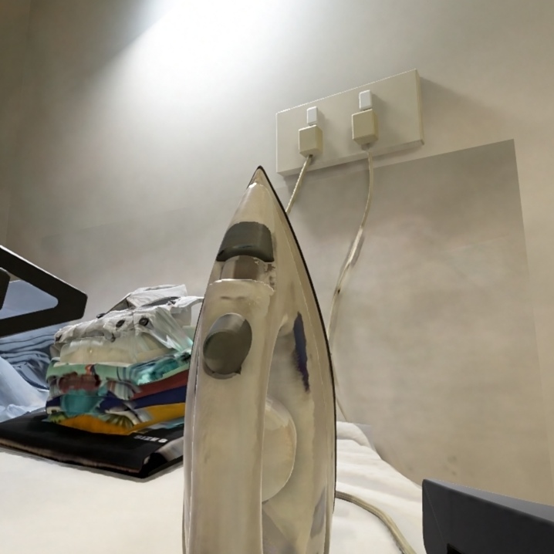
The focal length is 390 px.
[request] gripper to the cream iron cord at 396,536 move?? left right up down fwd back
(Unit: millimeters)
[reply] 99 millimetres right / 150 millimetres down / 221 millimetres forward
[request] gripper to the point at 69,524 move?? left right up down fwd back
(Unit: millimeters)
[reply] 177 millimetres left / 166 millimetres down / 263 millimetres forward
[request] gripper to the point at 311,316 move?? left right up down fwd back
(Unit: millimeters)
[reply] 30 millimetres right / 29 millimetres up / 133 millimetres forward
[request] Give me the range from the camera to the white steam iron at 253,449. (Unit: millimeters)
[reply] approximately 136 millimetres
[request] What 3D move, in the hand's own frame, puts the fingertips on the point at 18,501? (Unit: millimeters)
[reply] 255 millimetres left / 173 millimetres down / 309 millimetres forward
